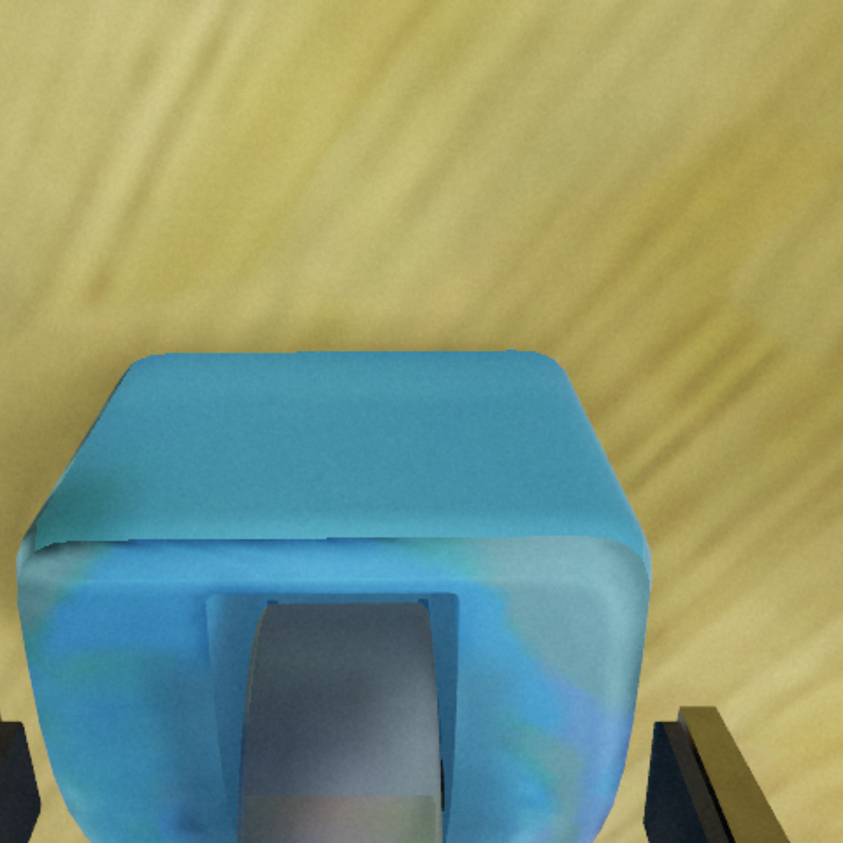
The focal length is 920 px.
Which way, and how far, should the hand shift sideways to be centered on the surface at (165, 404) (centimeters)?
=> It's 2 cm to the left.
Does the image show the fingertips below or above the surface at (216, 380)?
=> In the image, the fingertips are below the surface at (216, 380).
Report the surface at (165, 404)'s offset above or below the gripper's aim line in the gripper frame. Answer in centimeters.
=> Shift 4 cm up.
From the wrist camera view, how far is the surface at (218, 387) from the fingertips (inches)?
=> 2 in.
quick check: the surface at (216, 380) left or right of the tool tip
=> Going by the photo, left.
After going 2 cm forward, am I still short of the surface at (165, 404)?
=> No
